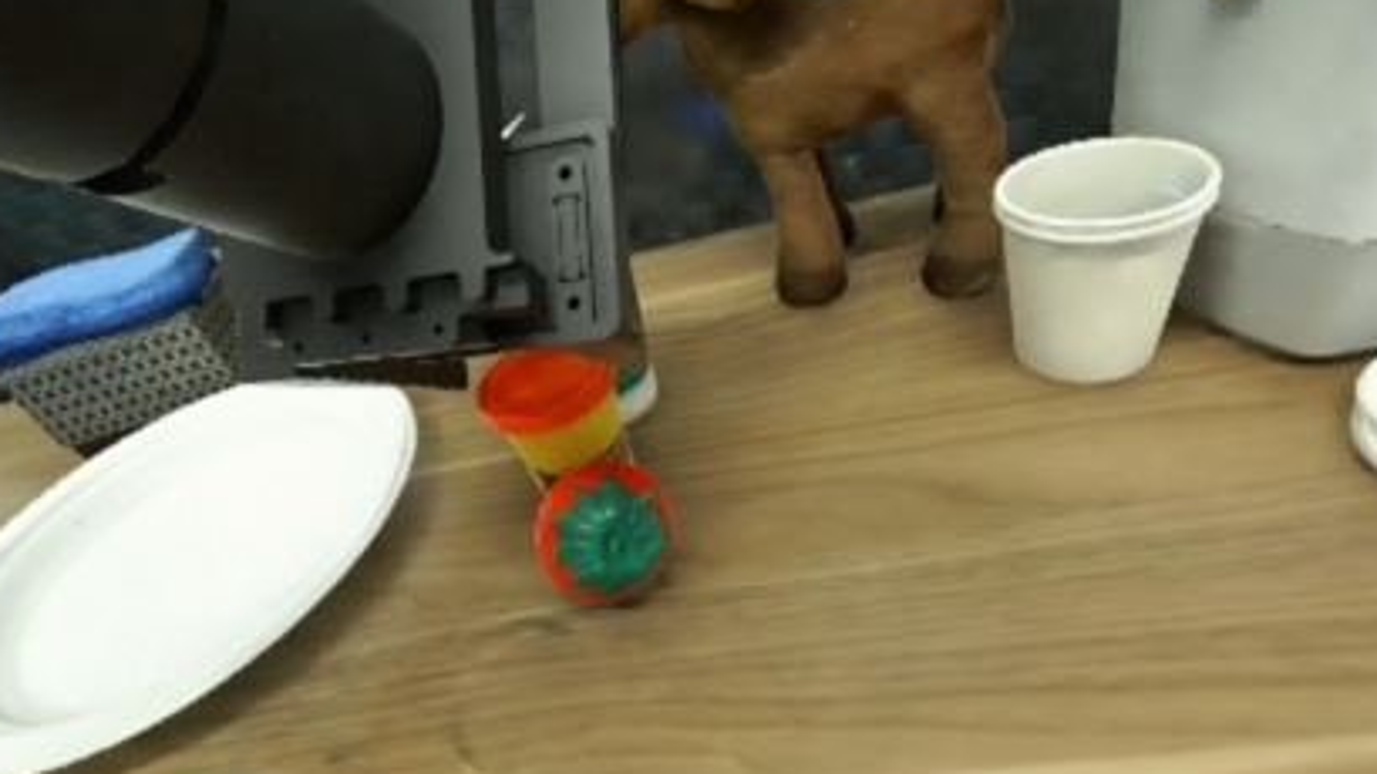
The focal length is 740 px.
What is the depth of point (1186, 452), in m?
0.23
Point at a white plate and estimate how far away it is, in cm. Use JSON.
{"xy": [116, 577], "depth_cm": 32.7}
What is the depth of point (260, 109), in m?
0.12
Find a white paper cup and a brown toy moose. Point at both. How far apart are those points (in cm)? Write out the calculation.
White paper cup: at (1095, 297), depth ≈ 23.6 cm
Brown toy moose: at (759, 52), depth ≈ 29.2 cm
Difference across the image ≈ 14.7 cm
Depth difference = 29.2 − 23.6 = 5.6 cm
Distance = √(difference across the image² + depth difference²) = √(14.7² + 5.6²) = 15.7 cm
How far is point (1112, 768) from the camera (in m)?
0.17
